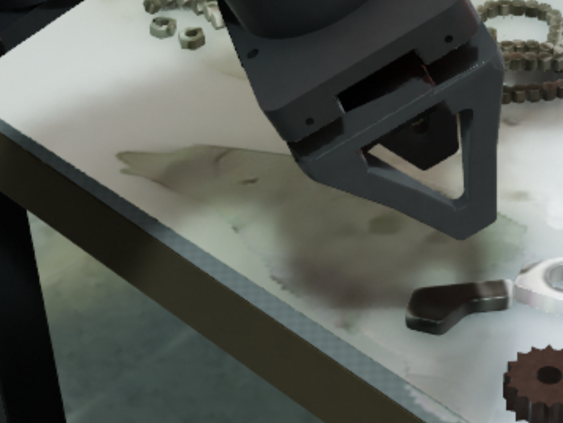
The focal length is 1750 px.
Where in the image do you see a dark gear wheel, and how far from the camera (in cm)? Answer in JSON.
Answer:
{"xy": [541, 387], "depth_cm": 60.7}

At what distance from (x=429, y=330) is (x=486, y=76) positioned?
0.166 metres

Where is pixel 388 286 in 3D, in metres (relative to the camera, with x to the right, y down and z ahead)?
(0.041, 0.029, 0.672)

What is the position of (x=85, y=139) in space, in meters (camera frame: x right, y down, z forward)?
(-0.084, -0.031, 0.759)

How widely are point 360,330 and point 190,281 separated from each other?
0.083m

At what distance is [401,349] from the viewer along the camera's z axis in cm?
64.4

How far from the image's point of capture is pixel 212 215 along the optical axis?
0.712 m

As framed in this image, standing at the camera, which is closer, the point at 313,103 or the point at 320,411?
the point at 313,103

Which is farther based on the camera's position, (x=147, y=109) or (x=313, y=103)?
(x=147, y=109)

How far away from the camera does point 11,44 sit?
1.587 feet

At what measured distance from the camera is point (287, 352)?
2.194ft

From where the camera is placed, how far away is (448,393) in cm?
62.4

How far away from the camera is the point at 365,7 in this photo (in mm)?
497

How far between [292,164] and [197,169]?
4.0cm

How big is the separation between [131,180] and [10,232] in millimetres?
289

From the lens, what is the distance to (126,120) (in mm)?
768

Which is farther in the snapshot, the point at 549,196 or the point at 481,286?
the point at 549,196

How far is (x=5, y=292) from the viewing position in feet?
3.364
